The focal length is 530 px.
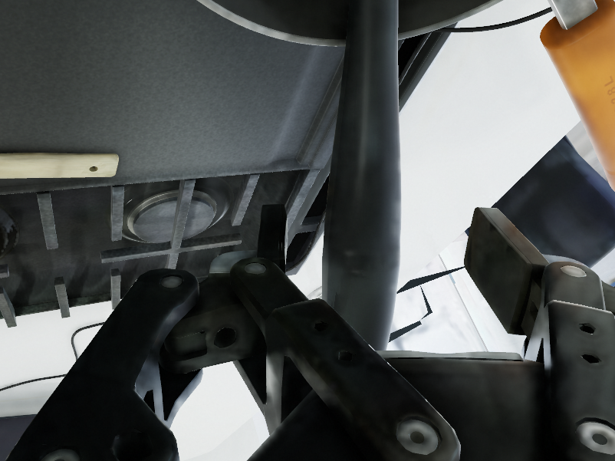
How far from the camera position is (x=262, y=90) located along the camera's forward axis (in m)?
0.390

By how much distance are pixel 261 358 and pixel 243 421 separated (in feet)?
6.139

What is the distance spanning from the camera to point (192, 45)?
0.333 m

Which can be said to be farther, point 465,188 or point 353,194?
point 465,188

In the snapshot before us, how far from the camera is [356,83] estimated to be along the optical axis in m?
0.178

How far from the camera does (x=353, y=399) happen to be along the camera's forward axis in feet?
0.258

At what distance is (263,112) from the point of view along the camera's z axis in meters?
0.412

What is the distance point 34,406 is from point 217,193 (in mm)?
672

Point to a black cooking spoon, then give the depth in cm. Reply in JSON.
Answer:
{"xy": [371, 206], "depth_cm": 19.1}

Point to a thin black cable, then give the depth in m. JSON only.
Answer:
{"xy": [519, 21], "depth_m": 0.356}

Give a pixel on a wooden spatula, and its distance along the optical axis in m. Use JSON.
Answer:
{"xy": [103, 167], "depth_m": 0.399}

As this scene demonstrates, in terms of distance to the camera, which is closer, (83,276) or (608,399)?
(608,399)

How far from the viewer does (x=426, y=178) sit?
67.2 centimetres

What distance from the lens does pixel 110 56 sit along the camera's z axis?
1.047ft

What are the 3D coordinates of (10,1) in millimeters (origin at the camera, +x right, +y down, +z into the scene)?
(-156, -120, 269)

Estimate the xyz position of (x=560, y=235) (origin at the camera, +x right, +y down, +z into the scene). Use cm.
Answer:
(52.6, 1.1, 112.0)

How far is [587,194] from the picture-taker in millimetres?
992

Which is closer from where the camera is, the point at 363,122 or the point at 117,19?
the point at 363,122

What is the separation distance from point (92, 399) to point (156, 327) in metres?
0.020

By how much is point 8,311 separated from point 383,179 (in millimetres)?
508
